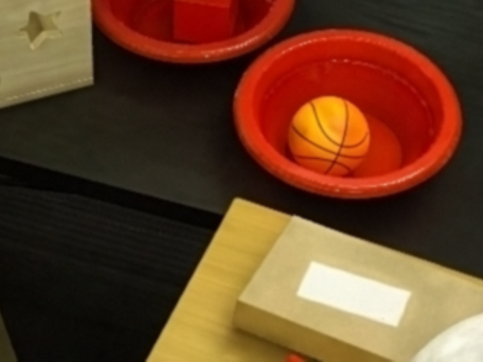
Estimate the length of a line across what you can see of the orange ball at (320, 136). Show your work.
True size ~ 6.1 cm
Edges: (288, 136), (369, 136)
Size in pixels = 369 - 288 = 81 px
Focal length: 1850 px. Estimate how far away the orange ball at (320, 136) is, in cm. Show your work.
Distance from the camera = focal length * true size / size in pixels = 1850 * 6.1 / 81 = 139.3 cm
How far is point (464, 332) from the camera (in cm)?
106.4
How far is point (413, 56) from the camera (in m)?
1.470
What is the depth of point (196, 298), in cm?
132.1
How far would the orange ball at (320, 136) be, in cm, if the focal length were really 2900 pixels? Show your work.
Distance from the camera = focal length * true size / size in pixels = 2900 * 6.1 / 81 = 218.4 cm
